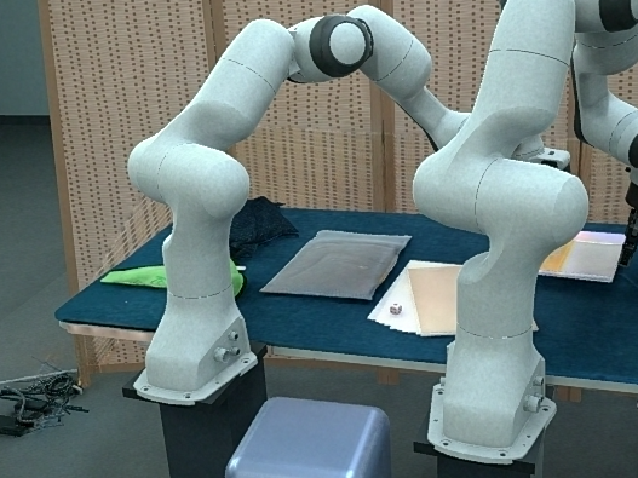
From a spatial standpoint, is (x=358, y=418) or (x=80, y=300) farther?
(x=80, y=300)

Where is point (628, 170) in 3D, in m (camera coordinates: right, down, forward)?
(0.593, -0.132, 1.593)

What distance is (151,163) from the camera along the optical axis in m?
1.327

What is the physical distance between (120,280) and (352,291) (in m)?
0.519

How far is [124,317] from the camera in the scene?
1.658 meters

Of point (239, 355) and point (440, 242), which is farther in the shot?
point (440, 242)

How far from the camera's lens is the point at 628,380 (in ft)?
4.405

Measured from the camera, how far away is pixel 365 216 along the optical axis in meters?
2.112

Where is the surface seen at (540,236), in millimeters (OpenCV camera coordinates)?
(289, -3, 1084)

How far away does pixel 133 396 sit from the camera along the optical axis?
1377 millimetres

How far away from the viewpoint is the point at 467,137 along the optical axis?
1139 millimetres

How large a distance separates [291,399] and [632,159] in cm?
73.0

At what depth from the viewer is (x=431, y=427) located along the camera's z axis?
1.218 meters

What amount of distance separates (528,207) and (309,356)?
1.933ft

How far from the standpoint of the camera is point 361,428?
1233 millimetres

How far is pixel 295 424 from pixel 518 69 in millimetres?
606

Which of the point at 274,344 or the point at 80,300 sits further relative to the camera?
the point at 80,300
